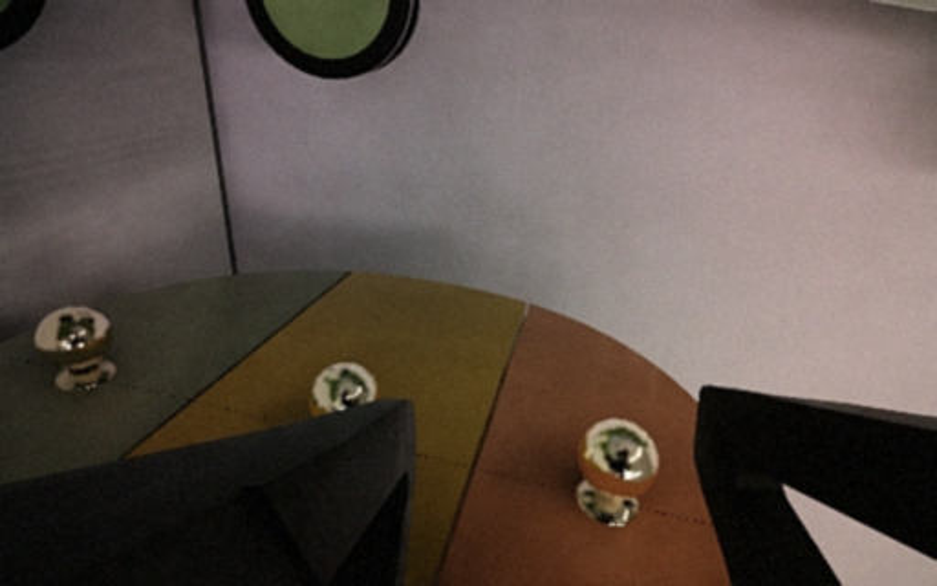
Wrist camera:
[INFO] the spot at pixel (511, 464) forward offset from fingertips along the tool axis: 4.7 centimeters.
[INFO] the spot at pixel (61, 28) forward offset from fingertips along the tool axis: 13.5 centimeters.
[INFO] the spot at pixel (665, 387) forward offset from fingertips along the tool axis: 8.9 centimeters.
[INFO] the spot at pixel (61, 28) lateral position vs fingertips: 16.4 centimeters to the left.
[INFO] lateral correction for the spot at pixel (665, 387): Right.
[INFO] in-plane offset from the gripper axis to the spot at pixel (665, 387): 5.7 centimeters to the right, then 3.3 centimeters down.
